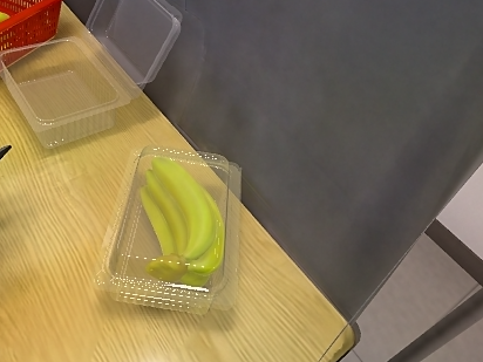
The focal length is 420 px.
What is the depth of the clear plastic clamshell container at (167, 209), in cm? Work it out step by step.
True span: about 19.2 cm
Edges: (160, 307), (186, 150)
Span in the image = sqrt((186 - 160)^2 + (307 - 150)^2) = 159 px
Depth = focal length * true span / span in the image = 420 * 19.2 / 159 = 50.7 cm
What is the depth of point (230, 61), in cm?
64.1
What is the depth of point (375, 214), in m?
0.46
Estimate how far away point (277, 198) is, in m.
0.60
